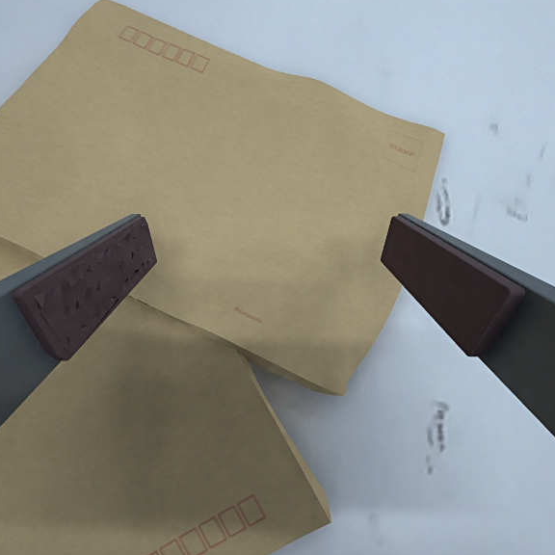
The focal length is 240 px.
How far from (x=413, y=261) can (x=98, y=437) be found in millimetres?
154

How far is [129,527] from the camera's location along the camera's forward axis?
10.1cm

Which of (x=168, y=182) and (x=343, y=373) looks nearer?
(x=343, y=373)

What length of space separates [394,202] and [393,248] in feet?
0.194

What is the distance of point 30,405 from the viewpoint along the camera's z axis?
0.352ft

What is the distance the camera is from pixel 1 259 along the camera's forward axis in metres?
0.126

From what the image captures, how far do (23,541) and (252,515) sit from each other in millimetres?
104

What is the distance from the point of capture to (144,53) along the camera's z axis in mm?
151

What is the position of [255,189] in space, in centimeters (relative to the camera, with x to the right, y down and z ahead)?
(-1.2, -4.9, 13.5)

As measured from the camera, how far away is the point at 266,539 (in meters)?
0.097

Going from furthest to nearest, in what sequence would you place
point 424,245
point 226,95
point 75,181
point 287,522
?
1. point 226,95
2. point 75,181
3. point 287,522
4. point 424,245

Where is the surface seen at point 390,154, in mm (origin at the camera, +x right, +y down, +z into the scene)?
(65, -70, 142)

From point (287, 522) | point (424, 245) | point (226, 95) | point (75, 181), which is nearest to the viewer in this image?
point (424, 245)

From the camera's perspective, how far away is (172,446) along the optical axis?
10.5cm

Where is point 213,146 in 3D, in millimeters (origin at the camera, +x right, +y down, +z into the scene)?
(-37, -74, 140)

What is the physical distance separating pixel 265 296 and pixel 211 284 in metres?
0.028

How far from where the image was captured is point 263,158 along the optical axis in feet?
0.458

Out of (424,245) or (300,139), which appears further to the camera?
(300,139)

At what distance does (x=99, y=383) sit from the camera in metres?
0.110

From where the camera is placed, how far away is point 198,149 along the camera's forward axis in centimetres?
13.9

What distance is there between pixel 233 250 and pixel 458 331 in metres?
0.099
